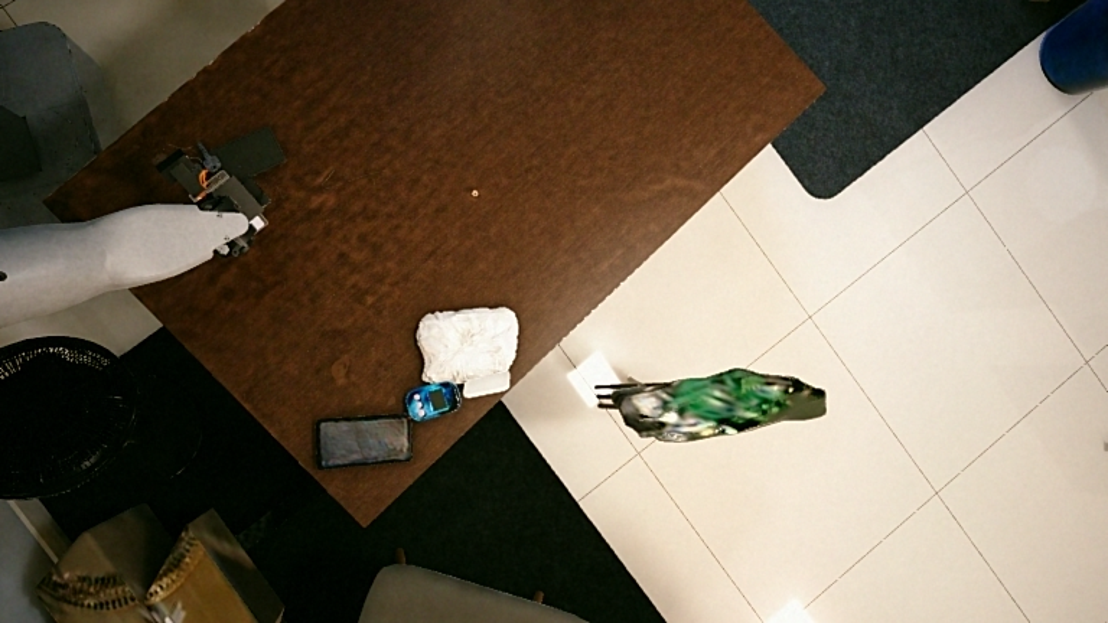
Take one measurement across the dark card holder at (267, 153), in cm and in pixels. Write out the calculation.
Physical size ≈ 12.0 cm
Edge pixels: (203, 164), (279, 146)
Apparent size = sqrt((279 - 203)^2 + (164 - 146)^2) = 78 px
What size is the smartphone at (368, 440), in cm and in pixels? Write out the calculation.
Physical size ≈ 15.0 cm
Edge pixels: (316, 444), (412, 438)
Apparent size = sqrt((412 - 316)^2 + (444 - 438)^2) = 96 px
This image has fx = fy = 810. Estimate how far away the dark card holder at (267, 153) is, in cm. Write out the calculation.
Distance = focal length * physical size / apparent size = 810 * 12.0 / 78 = 124.6 cm
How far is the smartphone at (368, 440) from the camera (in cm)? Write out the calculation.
Distance = focal length * physical size / apparent size = 810 * 15.0 / 96 = 126.6 cm
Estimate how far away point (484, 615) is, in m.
1.587
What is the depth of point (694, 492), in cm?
214.2
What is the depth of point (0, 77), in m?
1.706
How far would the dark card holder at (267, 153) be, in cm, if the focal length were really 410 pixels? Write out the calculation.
Distance = focal length * physical size / apparent size = 410 * 12.0 / 78 = 63.1 cm
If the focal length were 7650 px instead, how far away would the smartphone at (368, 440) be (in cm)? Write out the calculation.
Distance = focal length * physical size / apparent size = 7650 * 15.0 / 96 = 1195.3 cm
